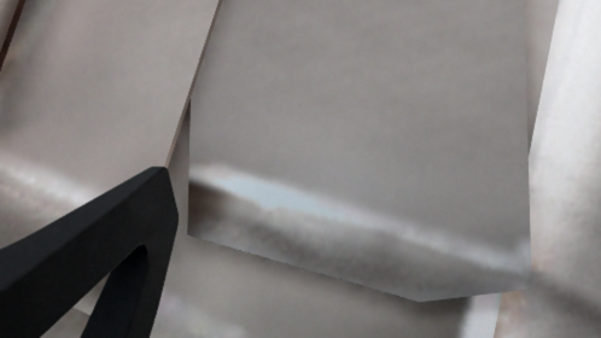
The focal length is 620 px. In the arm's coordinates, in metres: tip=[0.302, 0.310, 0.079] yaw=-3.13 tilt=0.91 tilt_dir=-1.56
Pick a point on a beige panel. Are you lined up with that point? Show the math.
Beige panel: pixel (320, 108)
Spot straight below the gripper: (404, 217)
Offset right in the image ≈ -0.022 m
Offset up in the image ≈ 0.027 m
Image right, in the arm's axes = (cos(yaw), sin(yaw)) = (cos(-3.13), sin(-3.13)) = (-1.000, -0.012)
Image up, in the arm's axes = (-sin(yaw), cos(yaw)) = (0.012, -1.000)
Move = offset right * image right + offset up * image up = -0.022 * (-1.000, -0.012) + 0.027 * (0.012, -1.000) = (0.022, -0.027) m
Target = tip + move = (0.302, 0.310) + (0.022, -0.027) = (0.324, 0.283) m
Length of the move = sqrt(0.022^2 + (-0.027)^2) = 0.035 m
Lined up (within 0.02 m)? 0.035 >= 0.02, so no
